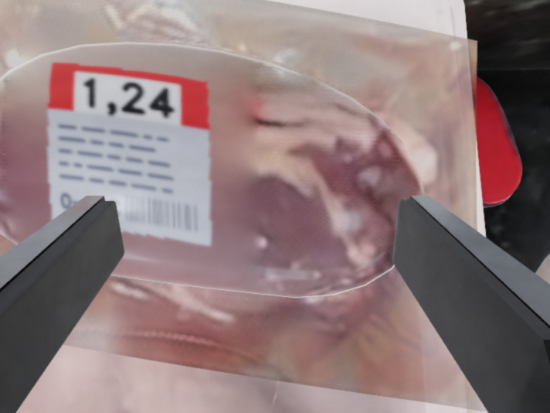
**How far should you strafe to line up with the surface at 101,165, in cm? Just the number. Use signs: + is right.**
-7.0

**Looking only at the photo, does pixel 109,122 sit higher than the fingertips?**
yes

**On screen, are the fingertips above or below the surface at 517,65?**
below

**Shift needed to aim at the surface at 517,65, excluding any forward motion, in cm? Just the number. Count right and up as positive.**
(23.1, 2.9)

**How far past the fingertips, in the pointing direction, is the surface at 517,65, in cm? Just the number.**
26.2

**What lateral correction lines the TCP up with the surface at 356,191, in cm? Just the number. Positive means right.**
4.4

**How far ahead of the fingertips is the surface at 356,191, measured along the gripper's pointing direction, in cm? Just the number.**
7.3

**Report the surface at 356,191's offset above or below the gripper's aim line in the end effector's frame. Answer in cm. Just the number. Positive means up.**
-1.9

